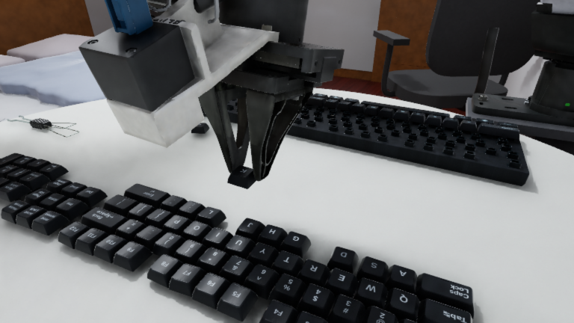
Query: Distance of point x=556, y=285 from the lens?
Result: 0.208 m
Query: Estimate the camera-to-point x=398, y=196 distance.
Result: 0.294 m
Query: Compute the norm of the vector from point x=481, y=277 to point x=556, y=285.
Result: 0.044 m
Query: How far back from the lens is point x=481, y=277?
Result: 0.214 m
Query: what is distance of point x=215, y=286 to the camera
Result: 0.194 m
